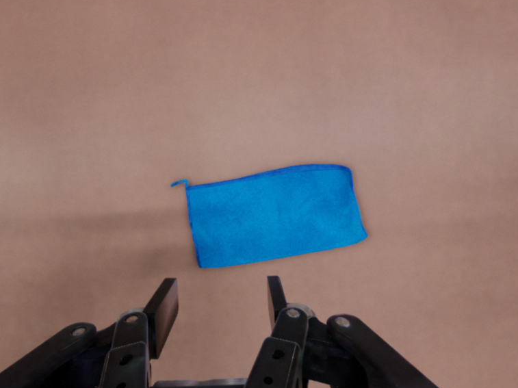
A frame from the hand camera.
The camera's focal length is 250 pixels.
What is the width of the blue towel? Tell me briefly. Looks like 6.1 in.
What length does the blue towel have? Tell me briefly. close to 11.5 in
